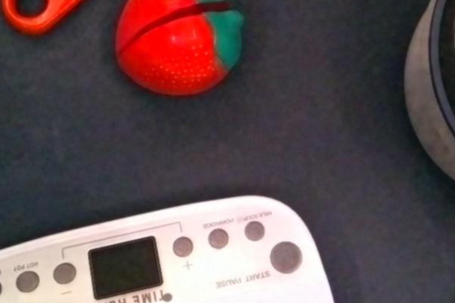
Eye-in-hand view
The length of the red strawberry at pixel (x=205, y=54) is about 50 mm.
